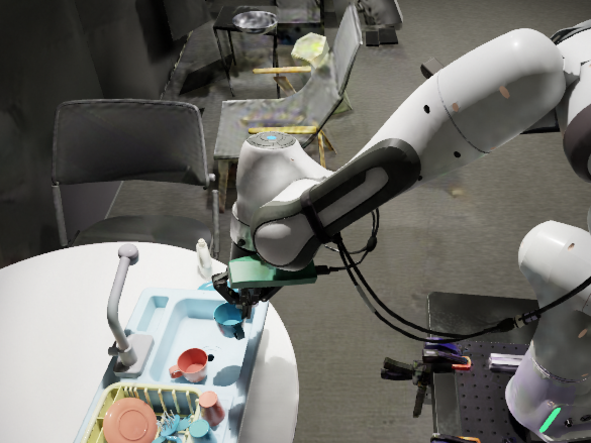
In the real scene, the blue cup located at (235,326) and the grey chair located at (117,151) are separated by 102.3 centimetres, point to point.
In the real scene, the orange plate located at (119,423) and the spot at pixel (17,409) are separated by 27.6 centimetres, point to point.
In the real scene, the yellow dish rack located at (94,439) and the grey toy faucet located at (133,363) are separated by 13.8 centimetres, point to point.
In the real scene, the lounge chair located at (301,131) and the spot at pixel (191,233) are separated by 105.3 centimetres, point to point.
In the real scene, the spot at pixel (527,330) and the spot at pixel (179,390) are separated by 76.8 centimetres, point to point.
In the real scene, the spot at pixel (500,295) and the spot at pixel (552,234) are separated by 193.5 centimetres, point to point.
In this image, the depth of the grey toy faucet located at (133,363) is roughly 98.7 centimetres.
